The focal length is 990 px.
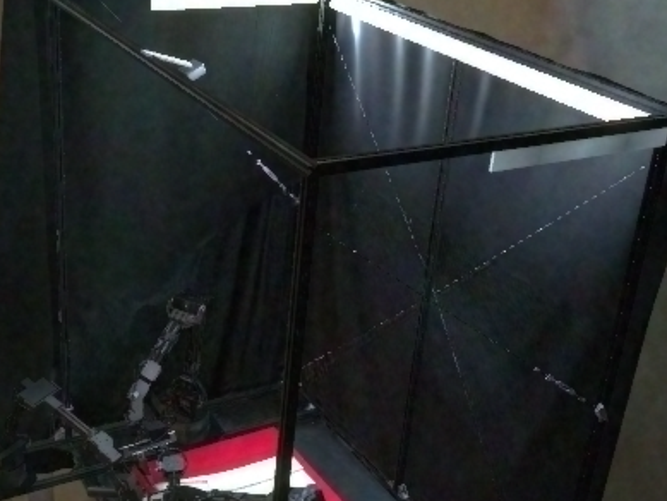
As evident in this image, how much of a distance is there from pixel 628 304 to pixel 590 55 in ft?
4.067

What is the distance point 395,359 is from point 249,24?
972 millimetres

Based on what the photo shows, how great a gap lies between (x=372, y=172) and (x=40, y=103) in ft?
2.860

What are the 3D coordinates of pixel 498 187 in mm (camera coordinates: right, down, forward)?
(364, -139, 2233)

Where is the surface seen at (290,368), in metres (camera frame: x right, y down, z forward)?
(-0.066, 0.181, 1.530)

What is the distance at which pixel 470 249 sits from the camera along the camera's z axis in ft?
7.687

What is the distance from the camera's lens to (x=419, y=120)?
245.3 centimetres

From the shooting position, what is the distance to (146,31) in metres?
2.478

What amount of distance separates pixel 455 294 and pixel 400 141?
0.412 m

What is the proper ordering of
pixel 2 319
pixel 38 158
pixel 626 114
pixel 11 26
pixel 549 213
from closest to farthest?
pixel 626 114 → pixel 549 213 → pixel 11 26 → pixel 38 158 → pixel 2 319

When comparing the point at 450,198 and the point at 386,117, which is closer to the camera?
the point at 450,198

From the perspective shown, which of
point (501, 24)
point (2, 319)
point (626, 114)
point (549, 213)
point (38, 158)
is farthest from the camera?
point (501, 24)

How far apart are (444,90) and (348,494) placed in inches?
45.13

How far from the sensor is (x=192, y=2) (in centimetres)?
248.2

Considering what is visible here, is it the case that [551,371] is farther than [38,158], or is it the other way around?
[38,158]

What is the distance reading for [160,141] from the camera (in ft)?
8.643

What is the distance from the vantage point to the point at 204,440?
285.3 centimetres

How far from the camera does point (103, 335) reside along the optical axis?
9.068 feet

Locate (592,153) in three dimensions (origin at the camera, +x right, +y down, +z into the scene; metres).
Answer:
(0.430, -0.161, 1.689)

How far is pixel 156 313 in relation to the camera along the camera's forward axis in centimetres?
295.7

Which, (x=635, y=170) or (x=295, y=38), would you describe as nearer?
(x=635, y=170)

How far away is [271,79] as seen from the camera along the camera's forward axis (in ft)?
8.957

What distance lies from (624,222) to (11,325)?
1646mm
